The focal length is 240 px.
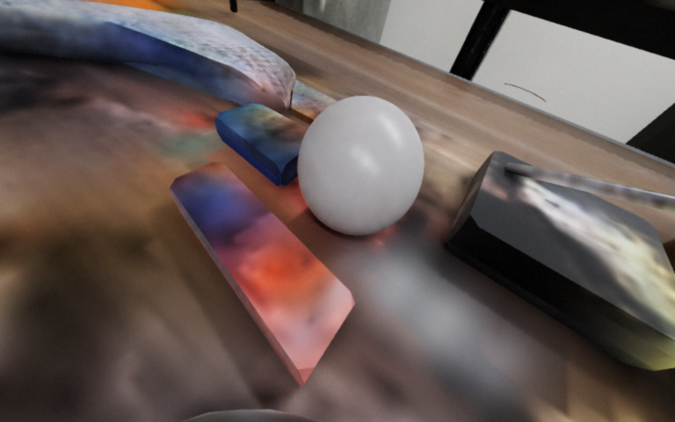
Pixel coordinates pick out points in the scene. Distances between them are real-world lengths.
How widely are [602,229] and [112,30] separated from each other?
0.856ft

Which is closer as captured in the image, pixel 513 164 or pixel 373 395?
pixel 373 395

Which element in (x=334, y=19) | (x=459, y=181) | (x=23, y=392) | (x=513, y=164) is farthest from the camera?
(x=334, y=19)

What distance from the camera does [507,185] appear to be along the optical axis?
10.7cm

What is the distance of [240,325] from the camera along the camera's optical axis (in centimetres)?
6.7

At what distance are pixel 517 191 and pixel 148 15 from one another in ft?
0.76

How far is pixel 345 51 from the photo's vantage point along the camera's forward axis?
26.4 cm

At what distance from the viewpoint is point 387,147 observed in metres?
0.07

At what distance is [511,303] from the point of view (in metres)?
0.09

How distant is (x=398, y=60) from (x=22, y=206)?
31.8 cm

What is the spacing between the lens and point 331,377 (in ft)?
0.21

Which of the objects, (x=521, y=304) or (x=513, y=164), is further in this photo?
(x=513, y=164)

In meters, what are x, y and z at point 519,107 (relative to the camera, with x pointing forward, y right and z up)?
(0.251, 0.188, 0.106)

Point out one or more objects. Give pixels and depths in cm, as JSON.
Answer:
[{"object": "small blue block", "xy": [257, 141], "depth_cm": 10.3}, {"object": "black block", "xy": [511, 232], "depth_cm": 8.6}, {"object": "white egg", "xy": [338, 149], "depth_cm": 7.3}]

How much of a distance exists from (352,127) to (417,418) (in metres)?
0.08

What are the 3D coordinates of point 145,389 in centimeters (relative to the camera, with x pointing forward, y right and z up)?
(5.4, -4.3, -4.0)

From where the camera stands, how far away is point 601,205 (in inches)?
4.41

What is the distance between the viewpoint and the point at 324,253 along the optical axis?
3.44 inches
